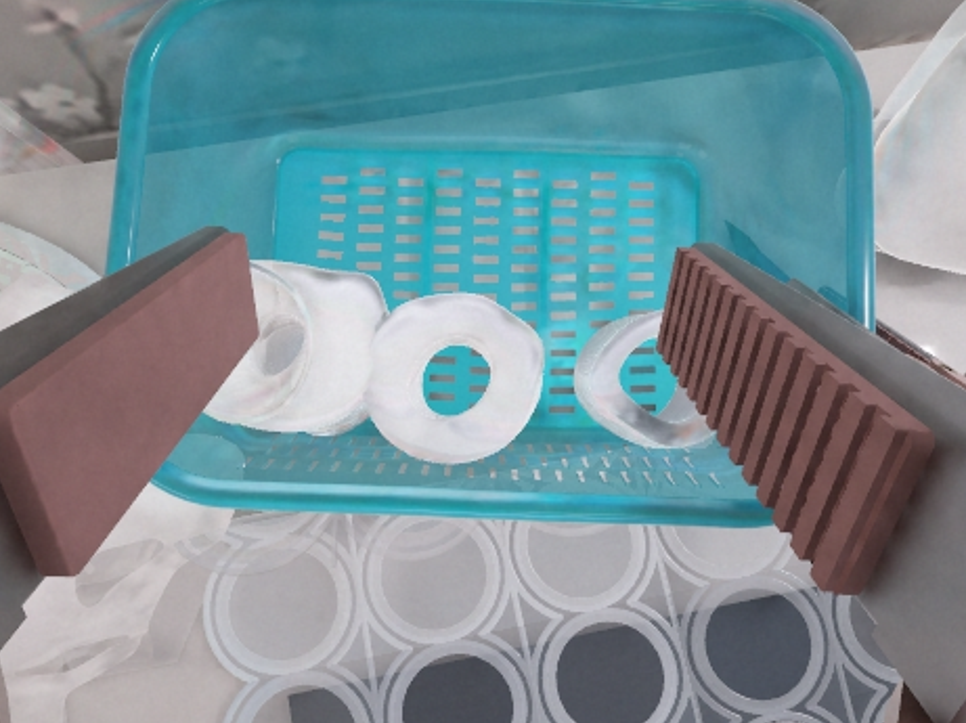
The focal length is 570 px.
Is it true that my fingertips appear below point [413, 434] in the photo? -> No.
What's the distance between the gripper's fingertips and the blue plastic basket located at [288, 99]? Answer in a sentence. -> From the fingertips, the distance to the blue plastic basket comes to 21.5 centimetres.
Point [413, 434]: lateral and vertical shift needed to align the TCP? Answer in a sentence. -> You point straight at point [413, 434] after moving 2.0 centimetres left and 10.0 centimetres down.
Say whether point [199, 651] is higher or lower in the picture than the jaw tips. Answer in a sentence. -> Point [199, 651] is lower in the picture.
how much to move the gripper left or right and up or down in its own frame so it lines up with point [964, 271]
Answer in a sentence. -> The in-plane displacement from the gripper axis to point [964, 271] amounts to 25.4 centimetres right and 5.6 centimetres down.
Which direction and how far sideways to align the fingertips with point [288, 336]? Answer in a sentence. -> Centering the tool tip on point [288, 336] calls for a sideways translation of 7.9 centimetres left.
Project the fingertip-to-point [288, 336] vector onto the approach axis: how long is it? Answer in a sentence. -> Projected onto the approach axis, the distance from the fingertips to point [288, 336] comes to 13.1 centimetres.
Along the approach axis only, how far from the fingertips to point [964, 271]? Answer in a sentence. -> Along the gripper's pointing direction, point [964, 271] lies ahead of the fingertips by 17.1 centimetres.
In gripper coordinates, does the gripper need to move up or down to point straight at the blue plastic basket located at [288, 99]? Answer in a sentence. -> In the gripper's own frame, the vertical direction toward the blue plastic basket located at [288, 99] is up.
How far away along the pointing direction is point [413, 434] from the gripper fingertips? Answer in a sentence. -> Counting only the direction the gripper points, point [413, 434] is ahead of the jaw tips by 9.2 centimetres.
